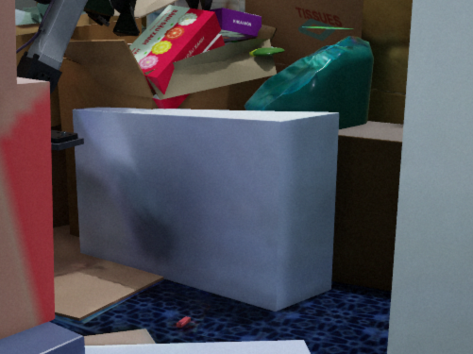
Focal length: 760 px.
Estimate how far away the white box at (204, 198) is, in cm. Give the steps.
Physical span ~ 37.8 cm
Edge pixels: (202, 289), (206, 109)
Span in the image = sqrt((206 - 202)**2 + (289 - 109)**2) = 180 px
Depth = focal length * physical span / span in the image = 760 * 37.8 / 180 = 159.6 cm
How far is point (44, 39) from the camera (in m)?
1.52
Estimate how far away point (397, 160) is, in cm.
157.7
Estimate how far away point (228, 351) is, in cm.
133.5
